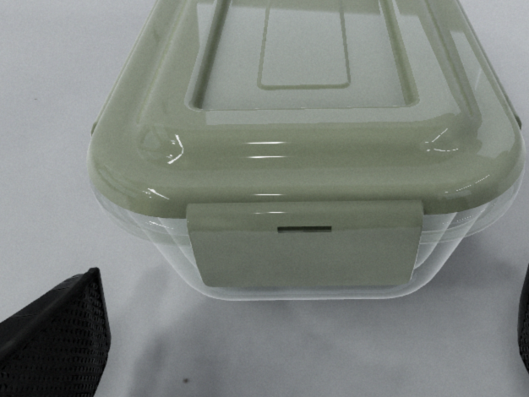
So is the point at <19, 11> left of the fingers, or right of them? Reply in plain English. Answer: Relative to my fingers, the point at <19, 11> is on my left.
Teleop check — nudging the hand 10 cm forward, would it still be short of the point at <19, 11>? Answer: yes
